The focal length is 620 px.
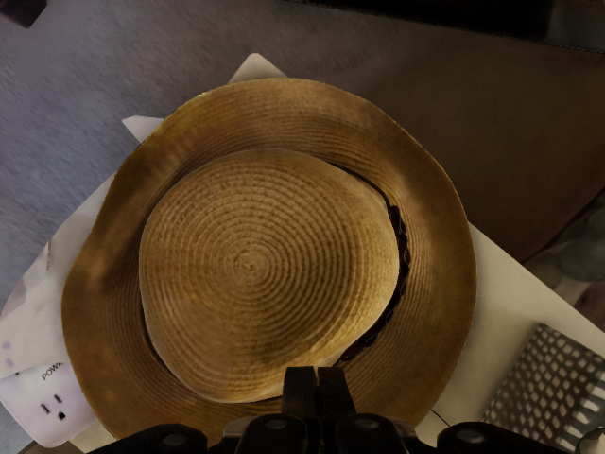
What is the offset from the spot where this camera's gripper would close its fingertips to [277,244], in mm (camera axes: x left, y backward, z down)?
(19, -225, -36)

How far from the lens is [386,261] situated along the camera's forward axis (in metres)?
0.383

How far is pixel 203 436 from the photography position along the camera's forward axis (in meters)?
0.110

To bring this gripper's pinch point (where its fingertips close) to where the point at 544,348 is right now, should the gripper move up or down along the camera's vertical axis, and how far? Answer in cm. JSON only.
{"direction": "down", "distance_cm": 4.5}

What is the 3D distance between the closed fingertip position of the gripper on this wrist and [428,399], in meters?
0.333

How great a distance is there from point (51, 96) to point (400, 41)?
26.76 inches

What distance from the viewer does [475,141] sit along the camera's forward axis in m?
1.164

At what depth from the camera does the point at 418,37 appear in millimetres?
1162

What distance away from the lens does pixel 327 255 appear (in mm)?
378

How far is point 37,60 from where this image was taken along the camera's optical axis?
1192 millimetres

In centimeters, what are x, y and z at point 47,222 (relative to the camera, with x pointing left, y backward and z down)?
(49.8, -120.3, -0.8)

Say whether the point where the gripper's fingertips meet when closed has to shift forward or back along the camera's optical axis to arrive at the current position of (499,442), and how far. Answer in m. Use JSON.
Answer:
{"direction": "back", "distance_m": 0.053}

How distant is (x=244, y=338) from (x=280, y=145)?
17.5 cm

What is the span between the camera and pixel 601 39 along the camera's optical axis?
3.329 ft

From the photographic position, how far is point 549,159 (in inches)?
45.66

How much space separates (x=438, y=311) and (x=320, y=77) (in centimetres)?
77.4

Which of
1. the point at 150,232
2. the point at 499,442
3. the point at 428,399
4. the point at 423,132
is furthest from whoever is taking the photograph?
the point at 423,132

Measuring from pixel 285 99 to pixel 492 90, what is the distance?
78.1 centimetres

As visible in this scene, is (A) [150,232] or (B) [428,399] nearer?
(A) [150,232]

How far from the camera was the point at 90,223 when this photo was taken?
0.489m

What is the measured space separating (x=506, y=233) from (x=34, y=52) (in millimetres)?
971

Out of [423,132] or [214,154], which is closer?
[214,154]

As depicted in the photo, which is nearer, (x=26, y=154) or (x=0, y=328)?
(x=0, y=328)

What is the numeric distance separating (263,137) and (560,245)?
63.4 centimetres

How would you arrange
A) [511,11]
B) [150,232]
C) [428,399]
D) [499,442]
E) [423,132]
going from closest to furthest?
[499,442]
[150,232]
[428,399]
[511,11]
[423,132]

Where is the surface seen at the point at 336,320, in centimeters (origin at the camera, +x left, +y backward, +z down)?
(-2.0, -36.7, 5.6)

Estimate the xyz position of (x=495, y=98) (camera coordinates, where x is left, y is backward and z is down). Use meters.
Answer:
(-0.364, -1.160, -0.242)
